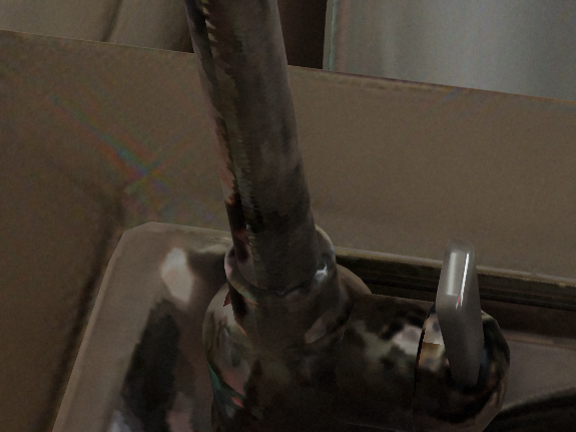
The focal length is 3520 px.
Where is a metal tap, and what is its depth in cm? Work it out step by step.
Pixel: (333, 408)
Opposite edges: (203, 345), (413, 376)
Span in the image = sqrt((413 - 203)^2 + (376 - 345)^2) = 212 px
Real span: about 5.2 cm
Distance from the camera = focal length * real span / span in the image = 3520 * 5.2 / 212 = 86.3 cm
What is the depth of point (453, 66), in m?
1.227
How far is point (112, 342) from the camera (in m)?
0.885
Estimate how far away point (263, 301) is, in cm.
81.8
